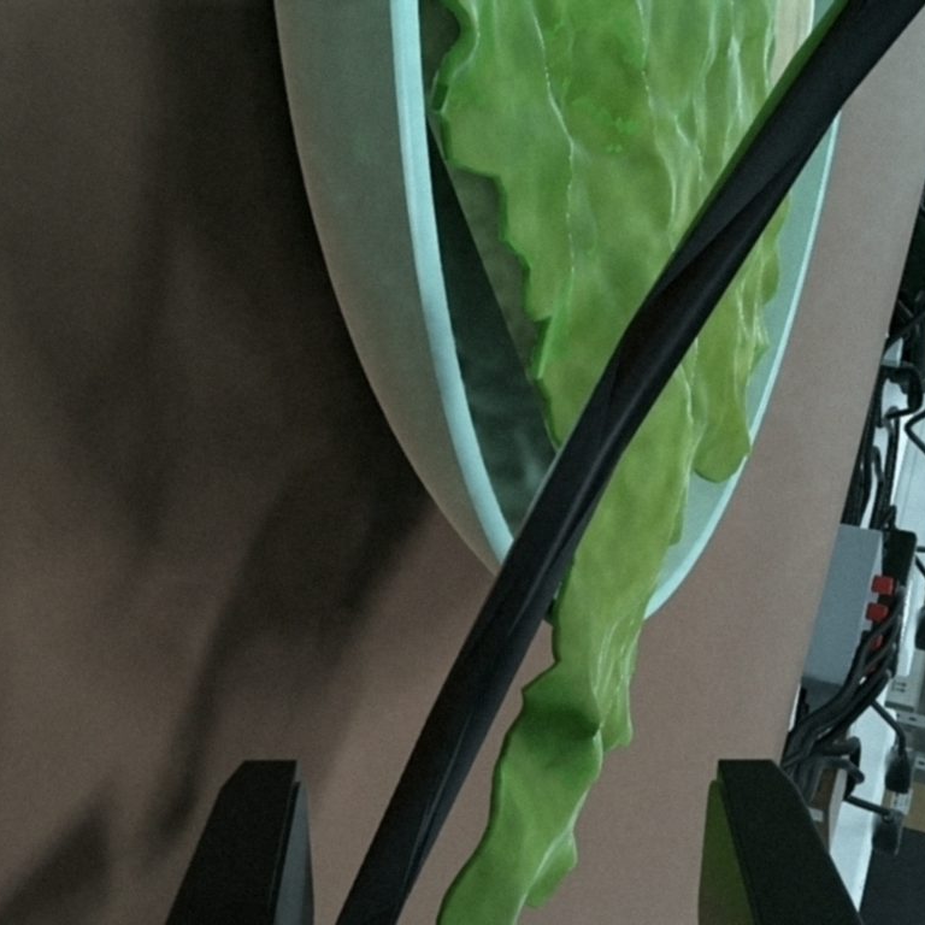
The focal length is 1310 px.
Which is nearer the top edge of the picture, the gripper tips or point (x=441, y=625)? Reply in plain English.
Point (x=441, y=625) is closer to the top edge than the gripper tips.
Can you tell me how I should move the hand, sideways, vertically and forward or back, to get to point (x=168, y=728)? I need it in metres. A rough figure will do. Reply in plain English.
Expressed in the hand's own frame, the displacement to point (x=168, y=728) is 0.04m to the left, 0.01m up and 0.01m forward.
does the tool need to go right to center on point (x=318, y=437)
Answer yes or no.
no
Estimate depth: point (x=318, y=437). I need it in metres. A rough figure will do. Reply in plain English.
Along the camera's viewing axis, point (x=318, y=437) is 0.16m out.
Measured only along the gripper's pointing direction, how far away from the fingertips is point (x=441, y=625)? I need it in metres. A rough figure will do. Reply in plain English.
Counting only the direction the gripper points, point (x=441, y=625) is ahead of the jaw tips by 0.07m.
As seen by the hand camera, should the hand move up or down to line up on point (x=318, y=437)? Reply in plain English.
To line up on point (x=318, y=437), the camera view shows the gripper should go up.
